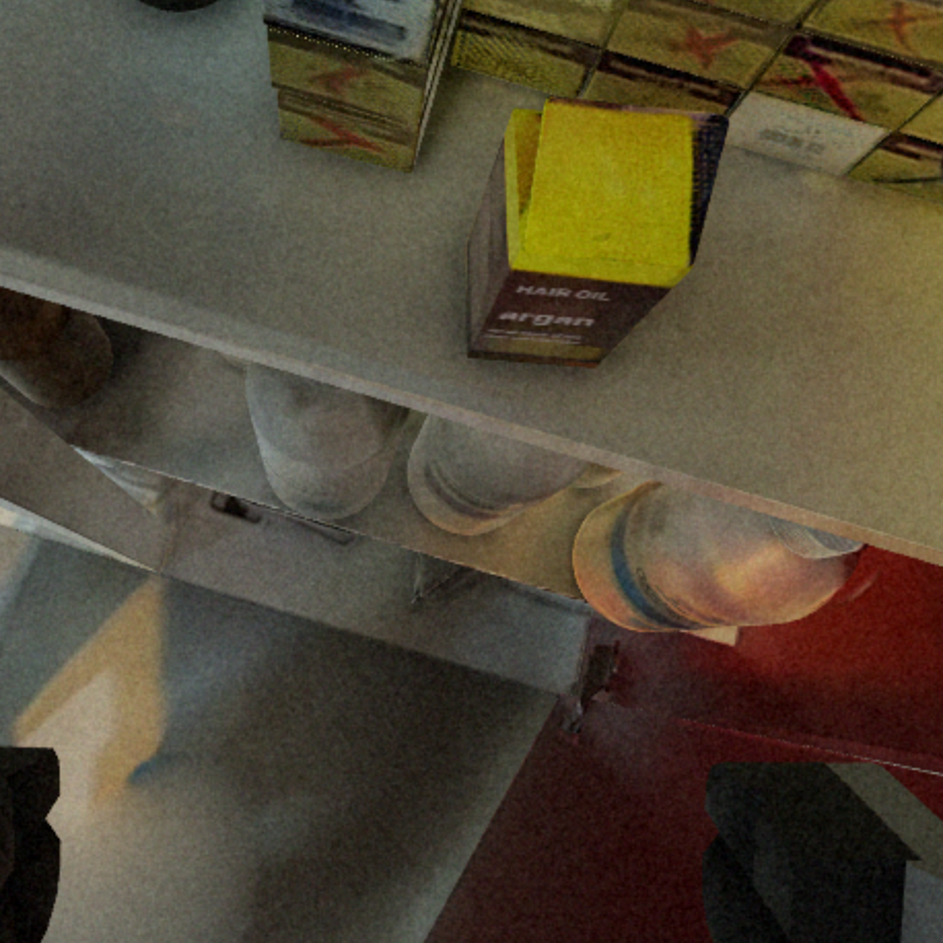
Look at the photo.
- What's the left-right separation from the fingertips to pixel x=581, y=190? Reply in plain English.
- 4.5cm to the right, roughly.
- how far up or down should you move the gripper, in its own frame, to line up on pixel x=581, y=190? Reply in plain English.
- Shift 7.5cm up.
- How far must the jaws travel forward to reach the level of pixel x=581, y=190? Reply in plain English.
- Something like 11.9cm.
